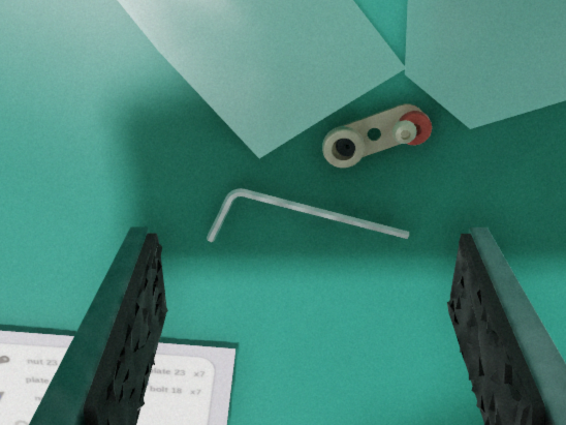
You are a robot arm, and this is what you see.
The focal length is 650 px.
Query: Seen from the camera, which is farther off, pixel (464,422) or the silver hex key at (246,192)? Answer in a sentence.
Result: My answer is pixel (464,422).
Query: Depth of the pale translucent sheet at (323,52) from the viewer? (Unit: metres) Tell me briefly.
Result: 0.143 m.
Query: How far are the pale translucent sheet at (323,52) and pixel (2,110) from each other? (Unit: metres) Tell me briefly.
Result: Close to 0.076 m.
